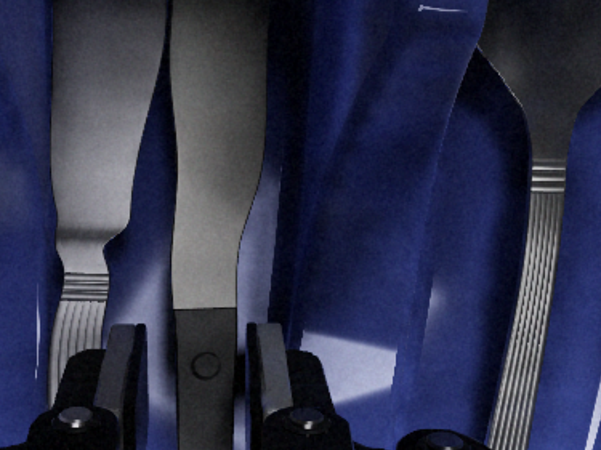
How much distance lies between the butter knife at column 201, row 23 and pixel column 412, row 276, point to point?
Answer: About 5.9 cm
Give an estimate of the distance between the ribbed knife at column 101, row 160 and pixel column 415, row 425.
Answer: About 8.2 cm
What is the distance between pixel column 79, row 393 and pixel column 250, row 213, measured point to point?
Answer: About 4.6 cm
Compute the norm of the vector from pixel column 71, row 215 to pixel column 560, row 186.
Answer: About 8.6 cm
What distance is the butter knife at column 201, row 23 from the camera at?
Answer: About 14.9 cm
